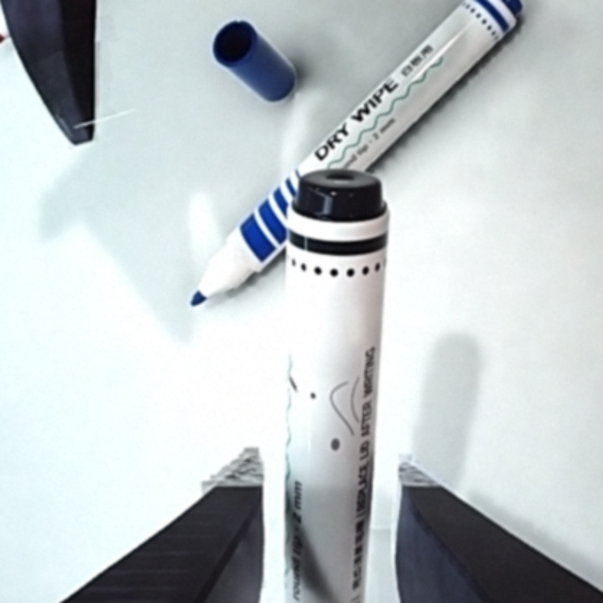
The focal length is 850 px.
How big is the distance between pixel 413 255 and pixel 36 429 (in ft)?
0.479

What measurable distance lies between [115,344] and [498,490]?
135mm

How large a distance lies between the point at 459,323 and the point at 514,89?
0.071 m

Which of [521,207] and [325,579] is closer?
[325,579]

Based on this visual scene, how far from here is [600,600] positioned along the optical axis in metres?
0.097

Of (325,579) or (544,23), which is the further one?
(544,23)

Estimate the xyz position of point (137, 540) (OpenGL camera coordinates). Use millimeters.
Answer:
(-53, -77, -277)

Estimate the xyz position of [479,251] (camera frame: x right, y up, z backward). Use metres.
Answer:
(0.052, 0.015, -0.246)

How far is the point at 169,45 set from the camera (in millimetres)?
302

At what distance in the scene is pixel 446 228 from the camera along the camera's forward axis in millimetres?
251

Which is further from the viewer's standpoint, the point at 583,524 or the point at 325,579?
the point at 583,524

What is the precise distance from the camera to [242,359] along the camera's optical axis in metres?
0.272

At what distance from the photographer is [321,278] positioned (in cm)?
12.2

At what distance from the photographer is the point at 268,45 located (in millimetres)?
259

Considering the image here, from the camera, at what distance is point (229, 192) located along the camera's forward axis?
28.3 cm

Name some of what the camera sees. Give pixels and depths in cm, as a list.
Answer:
- blue marker (410,100): 24.7 cm

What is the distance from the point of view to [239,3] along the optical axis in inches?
11.52

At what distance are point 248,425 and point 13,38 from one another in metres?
0.138
